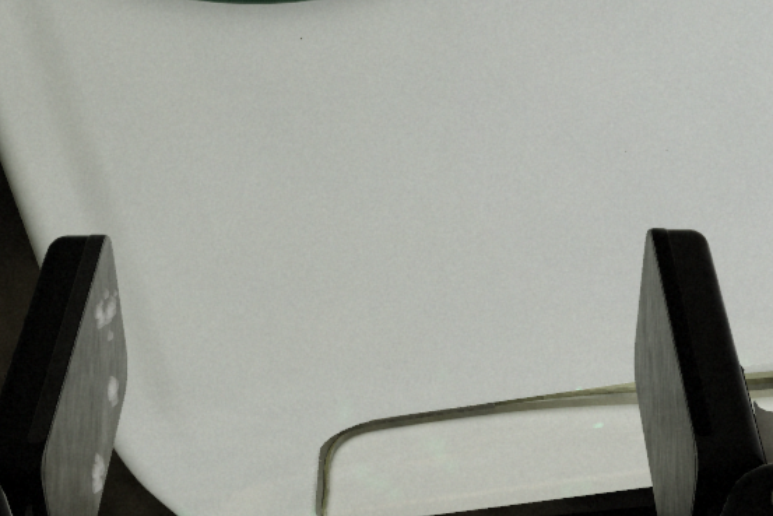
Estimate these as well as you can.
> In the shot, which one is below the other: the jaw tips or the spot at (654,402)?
the spot at (654,402)
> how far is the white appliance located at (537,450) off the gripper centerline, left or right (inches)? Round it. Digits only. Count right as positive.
+2
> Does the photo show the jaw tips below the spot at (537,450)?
no
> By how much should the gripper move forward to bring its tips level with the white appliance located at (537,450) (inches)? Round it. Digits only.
12
